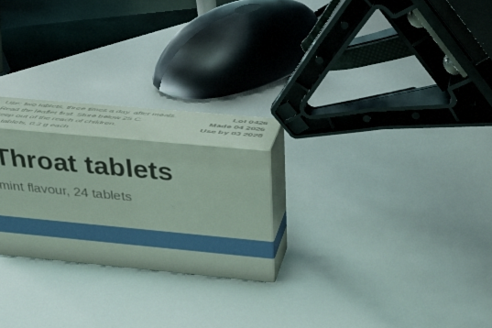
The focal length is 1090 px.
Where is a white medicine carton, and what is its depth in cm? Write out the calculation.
Pixel: (149, 192)
Opposite edges: (122, 267), (135, 107)
Size in pixels = sqrt((135 - 122)^2 + (267 - 107)^2) = 161 px
Actual size ≈ 6.6 cm
Distance = focal length * actual size / size in pixels = 1090 * 6.6 / 161 = 44.7 cm
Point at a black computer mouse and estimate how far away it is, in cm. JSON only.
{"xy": [251, 39], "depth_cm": 57.3}
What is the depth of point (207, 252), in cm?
43.1
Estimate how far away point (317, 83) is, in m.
0.36
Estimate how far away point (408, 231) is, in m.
0.47
